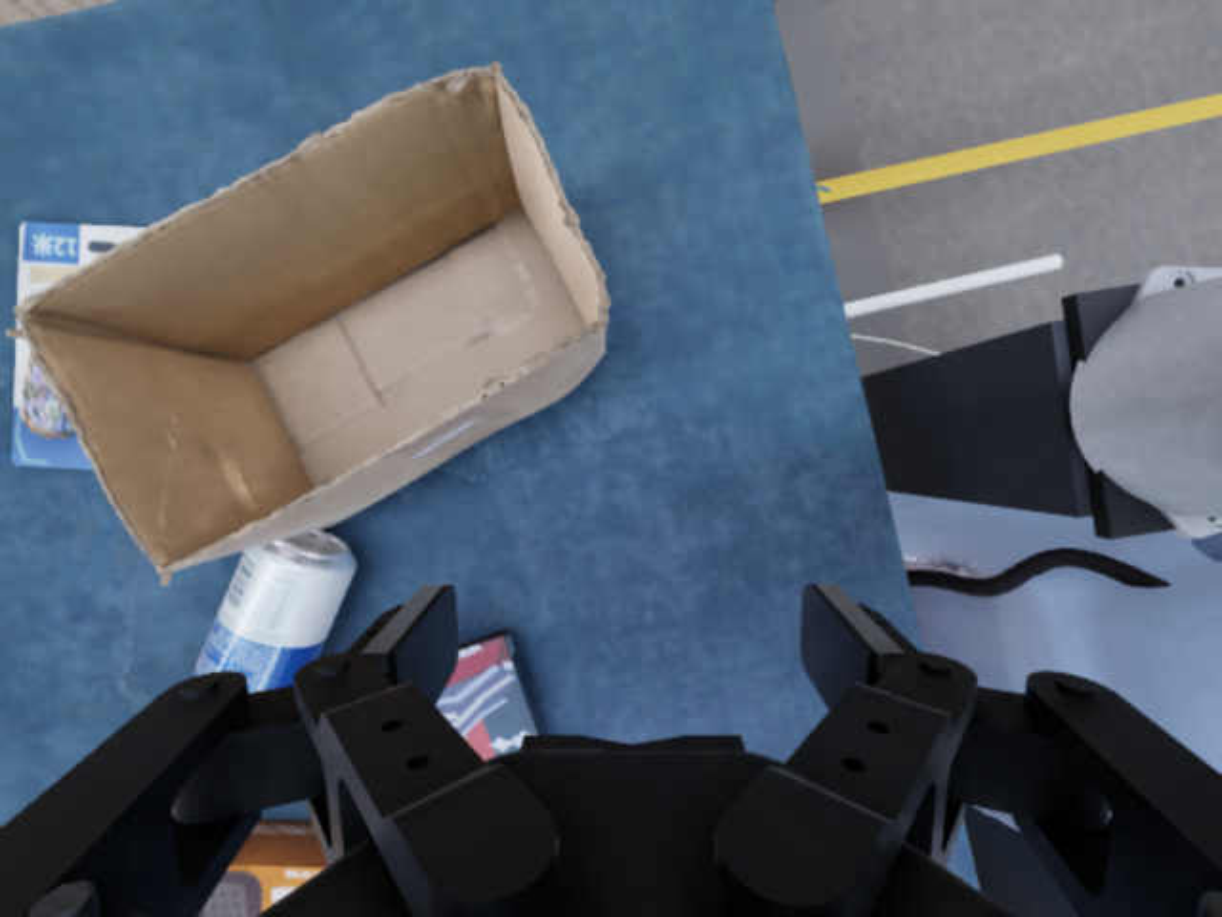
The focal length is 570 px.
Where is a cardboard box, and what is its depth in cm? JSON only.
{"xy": [304, 297], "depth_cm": 34.7}
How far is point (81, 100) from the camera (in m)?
0.39
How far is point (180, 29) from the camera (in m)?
0.39
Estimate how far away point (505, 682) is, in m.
0.38
